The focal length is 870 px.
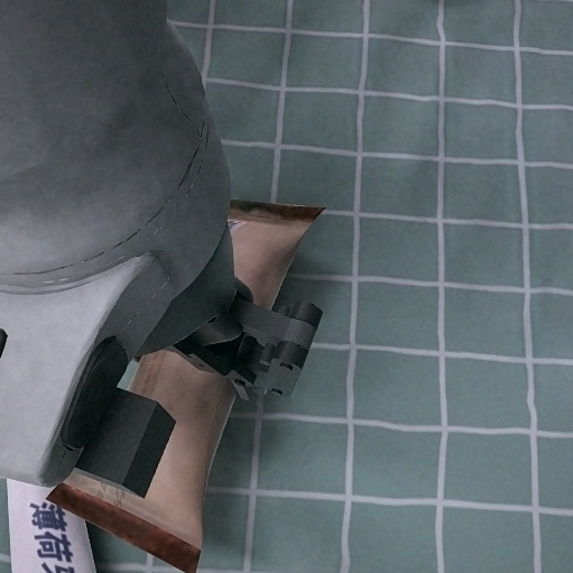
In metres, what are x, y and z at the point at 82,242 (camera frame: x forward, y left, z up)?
(0.208, 0.049, 0.011)

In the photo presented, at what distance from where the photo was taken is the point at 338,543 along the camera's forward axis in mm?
433

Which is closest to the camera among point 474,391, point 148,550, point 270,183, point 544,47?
point 148,550

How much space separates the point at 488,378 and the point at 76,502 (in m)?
0.220

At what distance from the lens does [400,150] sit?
1.660ft

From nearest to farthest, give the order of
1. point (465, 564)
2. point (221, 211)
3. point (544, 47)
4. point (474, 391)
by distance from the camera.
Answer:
point (221, 211) → point (465, 564) → point (474, 391) → point (544, 47)

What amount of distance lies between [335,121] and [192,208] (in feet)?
0.960

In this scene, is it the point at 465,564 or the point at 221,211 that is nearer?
the point at 221,211

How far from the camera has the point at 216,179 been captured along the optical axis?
0.246 metres

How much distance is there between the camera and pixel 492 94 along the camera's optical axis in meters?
0.522

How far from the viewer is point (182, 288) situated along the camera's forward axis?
0.840 feet

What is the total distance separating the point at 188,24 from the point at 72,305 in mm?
347

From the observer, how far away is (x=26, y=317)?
8.83 inches

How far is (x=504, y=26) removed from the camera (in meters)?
0.538

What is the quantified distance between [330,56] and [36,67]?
390 mm

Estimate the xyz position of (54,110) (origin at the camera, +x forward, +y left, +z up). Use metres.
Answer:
(0.164, 0.044, 0.033)

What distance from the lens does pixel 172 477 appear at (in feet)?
1.272

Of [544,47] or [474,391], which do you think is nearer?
[474,391]

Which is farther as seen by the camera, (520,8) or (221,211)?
(520,8)

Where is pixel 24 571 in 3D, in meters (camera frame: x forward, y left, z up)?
(0.399, 0.121, -0.131)

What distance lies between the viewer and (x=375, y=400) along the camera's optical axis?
457mm

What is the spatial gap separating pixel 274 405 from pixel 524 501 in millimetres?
136

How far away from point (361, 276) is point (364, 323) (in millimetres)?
27
